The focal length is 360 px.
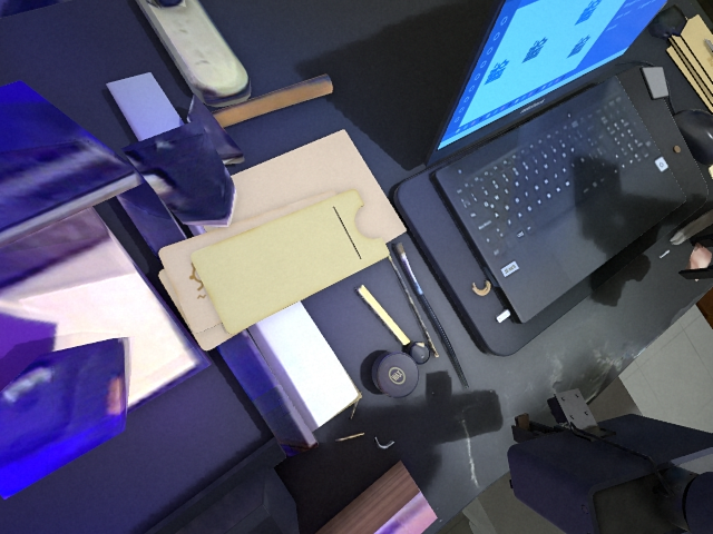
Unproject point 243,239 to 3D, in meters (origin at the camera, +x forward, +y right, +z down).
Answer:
(0.397, -0.126, -0.030)

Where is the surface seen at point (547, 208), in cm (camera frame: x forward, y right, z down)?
(49.7, 26.6, -8.1)

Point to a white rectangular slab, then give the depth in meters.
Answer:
[321, 381], 0.405 meters

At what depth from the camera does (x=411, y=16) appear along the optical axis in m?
0.53

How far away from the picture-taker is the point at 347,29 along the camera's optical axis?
0.51 meters

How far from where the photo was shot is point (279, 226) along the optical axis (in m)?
0.41

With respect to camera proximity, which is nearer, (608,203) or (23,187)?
(23,187)

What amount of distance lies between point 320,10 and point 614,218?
51.6cm

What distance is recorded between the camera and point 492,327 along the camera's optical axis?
46.5 cm

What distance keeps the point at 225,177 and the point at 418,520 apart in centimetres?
33.2

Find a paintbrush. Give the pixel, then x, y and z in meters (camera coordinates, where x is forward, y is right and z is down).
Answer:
(417, 287), at (0.461, 0.078, 0.027)

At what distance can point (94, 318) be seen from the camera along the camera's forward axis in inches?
14.18

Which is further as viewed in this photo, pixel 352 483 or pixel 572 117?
pixel 572 117

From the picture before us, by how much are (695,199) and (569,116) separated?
0.27 meters

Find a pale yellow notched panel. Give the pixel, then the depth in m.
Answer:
(244, 261), 0.392 m

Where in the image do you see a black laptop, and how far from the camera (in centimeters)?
[541,186], 50.1 centimeters

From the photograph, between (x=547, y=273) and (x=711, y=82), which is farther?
(x=711, y=82)

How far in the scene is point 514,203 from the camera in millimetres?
487

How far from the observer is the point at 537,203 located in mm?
495

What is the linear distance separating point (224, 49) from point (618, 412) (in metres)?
1.27

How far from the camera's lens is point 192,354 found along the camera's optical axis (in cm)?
37.5
